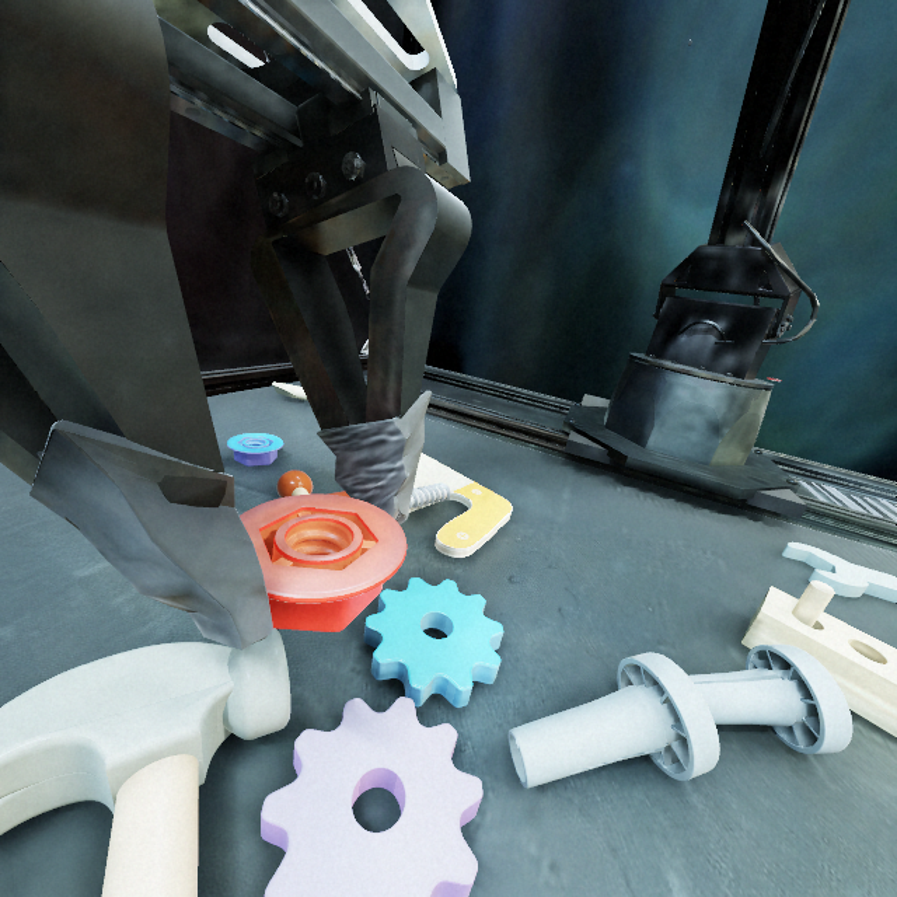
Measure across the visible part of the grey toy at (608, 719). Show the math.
Physical span ≈ 5.2 cm
Edges: (525, 724), (710, 714)
Apparent span = √((710 − 525)² + (724 − 714)²) = 185 px
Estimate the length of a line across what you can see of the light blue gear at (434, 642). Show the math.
Physical span ≈ 5.4 cm
Edges: (363, 639), (500, 645)
Apparent span = √((500 − 363)² + (645 − 639)²) = 137 px
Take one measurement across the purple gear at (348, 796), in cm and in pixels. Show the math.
Physical span ≈ 5.3 cm
Edges: (268, 796), (481, 796)
Apparent span = 481 − 268 = 213 px
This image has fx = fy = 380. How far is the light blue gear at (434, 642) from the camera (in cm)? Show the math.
Depth = focal length × physical span ÷ apparent span = 380 × 5.4 ÷ 137 = 15.0 cm
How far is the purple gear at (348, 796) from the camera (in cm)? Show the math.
Depth = focal length × physical span ÷ apparent span = 380 × 5.3 ÷ 213 = 9.5 cm
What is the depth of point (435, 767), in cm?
10.4
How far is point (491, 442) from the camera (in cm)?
38.9
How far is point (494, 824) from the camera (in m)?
0.103
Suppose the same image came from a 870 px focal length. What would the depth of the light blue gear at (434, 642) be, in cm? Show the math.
Depth = focal length × physical span ÷ apparent span = 870 × 5.4 ÷ 137 = 34.3 cm
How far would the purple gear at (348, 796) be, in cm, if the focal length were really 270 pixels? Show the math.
Depth = focal length × physical span ÷ apparent span = 270 × 5.3 ÷ 213 = 6.7 cm
